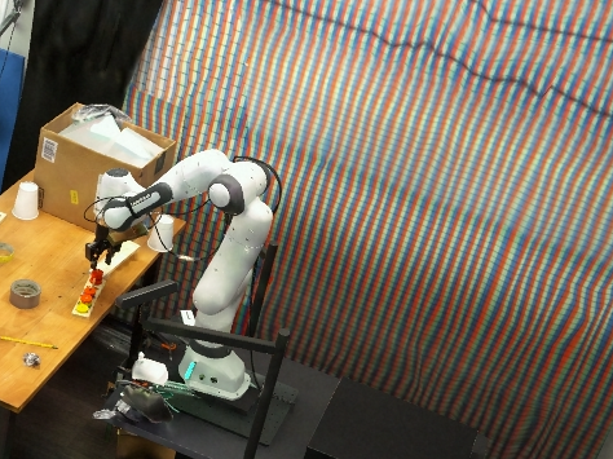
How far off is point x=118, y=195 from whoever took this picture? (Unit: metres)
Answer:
3.43 m.
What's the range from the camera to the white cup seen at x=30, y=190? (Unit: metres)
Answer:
Close to 3.84 m.
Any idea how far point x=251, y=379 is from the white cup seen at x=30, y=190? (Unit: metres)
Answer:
I'd say 0.99 m.
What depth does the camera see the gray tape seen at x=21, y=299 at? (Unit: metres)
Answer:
3.44 m from the camera.
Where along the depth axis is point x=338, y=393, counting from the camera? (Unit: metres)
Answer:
It's about 3.53 m away.
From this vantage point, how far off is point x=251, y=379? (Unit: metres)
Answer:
Somewhere near 3.62 m.
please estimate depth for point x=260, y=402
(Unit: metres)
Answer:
About 3.16 m from the camera.
